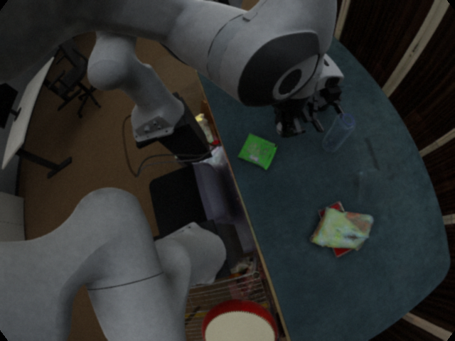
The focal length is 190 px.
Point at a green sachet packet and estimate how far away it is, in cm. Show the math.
Pixel: (260, 157)
Edge pixels: (243, 144), (273, 157)
Apparent size = sqrt((273 - 243)**2 + (157 - 144)**2) = 33 px
True size ~ 10.0 cm
Depth = focal length * true size / apparent size = 190 * 10.0 / 33 = 57.6 cm
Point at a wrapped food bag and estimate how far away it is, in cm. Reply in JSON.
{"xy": [336, 224], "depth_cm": 43.7}
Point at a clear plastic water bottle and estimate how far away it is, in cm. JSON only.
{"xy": [330, 141], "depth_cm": 48.0}
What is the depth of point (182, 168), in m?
1.23
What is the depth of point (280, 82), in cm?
15.4
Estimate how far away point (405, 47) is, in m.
0.47
